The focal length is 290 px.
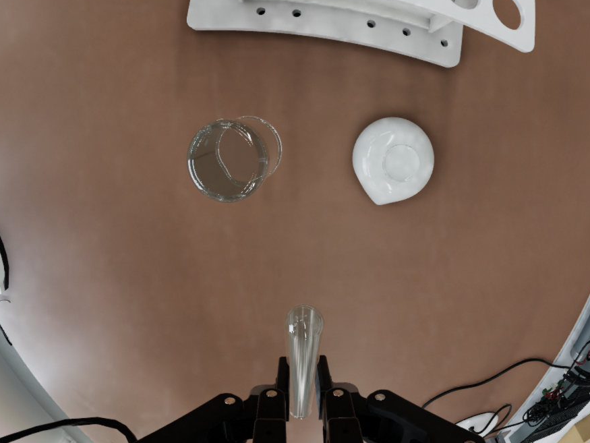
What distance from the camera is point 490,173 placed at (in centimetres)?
21.4

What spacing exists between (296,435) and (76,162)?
50.6 cm

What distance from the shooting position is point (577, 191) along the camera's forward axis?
21.0 centimetres

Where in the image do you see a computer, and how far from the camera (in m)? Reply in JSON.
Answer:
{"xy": [533, 432], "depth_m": 0.365}

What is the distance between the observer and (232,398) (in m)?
0.107

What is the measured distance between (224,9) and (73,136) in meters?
0.196

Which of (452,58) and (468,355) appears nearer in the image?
(452,58)

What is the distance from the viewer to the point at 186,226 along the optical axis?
0.821 ft

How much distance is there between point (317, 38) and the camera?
7.30 inches

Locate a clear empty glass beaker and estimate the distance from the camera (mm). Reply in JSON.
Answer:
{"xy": [216, 170], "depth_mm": 158}

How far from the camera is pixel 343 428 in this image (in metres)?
0.084

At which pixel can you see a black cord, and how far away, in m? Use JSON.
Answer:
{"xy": [553, 365], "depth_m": 0.315}

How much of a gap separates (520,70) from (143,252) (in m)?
0.409

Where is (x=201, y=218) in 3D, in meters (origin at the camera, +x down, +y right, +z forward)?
(-0.002, -0.083, 0.246)

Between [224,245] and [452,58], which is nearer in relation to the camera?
[452,58]

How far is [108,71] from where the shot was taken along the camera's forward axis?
197mm

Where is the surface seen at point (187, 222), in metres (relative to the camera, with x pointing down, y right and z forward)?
(0.001, -0.098, 0.249)

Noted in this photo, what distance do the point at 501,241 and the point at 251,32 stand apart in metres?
0.301

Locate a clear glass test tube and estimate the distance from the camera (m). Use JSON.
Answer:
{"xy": [303, 317], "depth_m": 0.117}

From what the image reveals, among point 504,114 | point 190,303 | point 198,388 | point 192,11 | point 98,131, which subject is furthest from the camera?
point 198,388

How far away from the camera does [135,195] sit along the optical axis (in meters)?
0.242

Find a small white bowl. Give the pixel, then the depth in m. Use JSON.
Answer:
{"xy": [401, 154], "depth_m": 0.194}

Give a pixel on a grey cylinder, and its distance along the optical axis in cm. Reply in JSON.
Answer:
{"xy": [585, 334], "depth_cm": 26.9}
